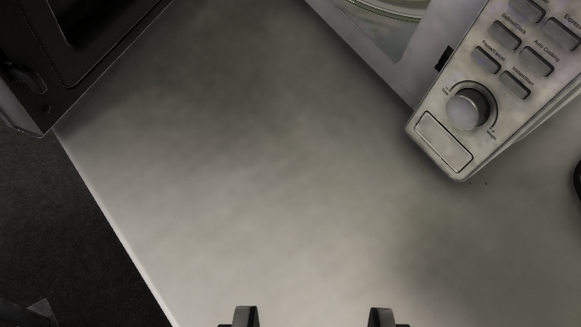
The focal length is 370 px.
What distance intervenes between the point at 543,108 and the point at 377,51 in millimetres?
184

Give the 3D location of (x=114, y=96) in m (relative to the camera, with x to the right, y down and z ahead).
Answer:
(-0.162, -0.061, 0.362)

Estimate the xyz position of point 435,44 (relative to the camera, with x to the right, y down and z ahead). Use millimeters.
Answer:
(130, -105, 333)

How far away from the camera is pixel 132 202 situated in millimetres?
310

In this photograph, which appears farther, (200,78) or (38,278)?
(38,278)

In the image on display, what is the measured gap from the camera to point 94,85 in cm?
36.5

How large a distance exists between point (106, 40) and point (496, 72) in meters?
0.322

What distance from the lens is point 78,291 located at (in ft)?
3.588

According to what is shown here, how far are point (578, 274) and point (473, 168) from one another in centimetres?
14.4

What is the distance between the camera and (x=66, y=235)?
46.22 inches

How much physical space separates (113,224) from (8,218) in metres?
1.138

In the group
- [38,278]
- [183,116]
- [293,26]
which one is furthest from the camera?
[38,278]

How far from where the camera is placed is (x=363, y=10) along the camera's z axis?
0.420 m

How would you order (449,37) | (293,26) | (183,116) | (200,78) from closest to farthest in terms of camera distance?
(449,37)
(183,116)
(200,78)
(293,26)

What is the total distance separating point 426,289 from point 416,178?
4.24 inches

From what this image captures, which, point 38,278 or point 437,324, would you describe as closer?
point 437,324

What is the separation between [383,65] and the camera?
396 millimetres

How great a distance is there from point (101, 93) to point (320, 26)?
0.250 meters

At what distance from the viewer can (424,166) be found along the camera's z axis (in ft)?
1.205

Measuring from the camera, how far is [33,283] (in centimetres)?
109.1

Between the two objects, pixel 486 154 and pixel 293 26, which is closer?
pixel 486 154

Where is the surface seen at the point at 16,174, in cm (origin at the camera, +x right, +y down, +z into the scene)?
(-87.4, 3.9, 125.6)

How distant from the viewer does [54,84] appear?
306 millimetres
